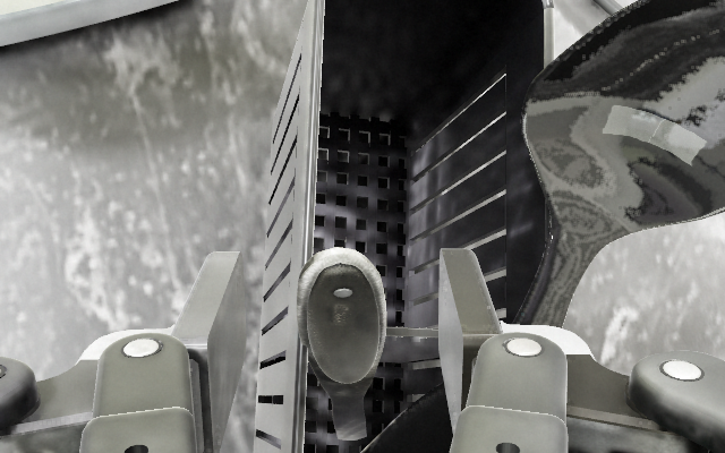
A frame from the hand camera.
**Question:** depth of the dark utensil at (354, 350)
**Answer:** About 181 mm.

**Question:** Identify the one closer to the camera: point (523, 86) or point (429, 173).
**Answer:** Point (523, 86).

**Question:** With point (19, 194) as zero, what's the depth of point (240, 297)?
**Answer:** About -126 mm.

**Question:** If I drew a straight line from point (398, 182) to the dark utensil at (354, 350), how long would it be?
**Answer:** About 135 mm.

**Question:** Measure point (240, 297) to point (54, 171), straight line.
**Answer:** About 156 mm.

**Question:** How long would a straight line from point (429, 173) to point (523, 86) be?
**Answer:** About 70 mm.

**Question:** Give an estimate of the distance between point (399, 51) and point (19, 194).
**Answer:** About 134 mm.

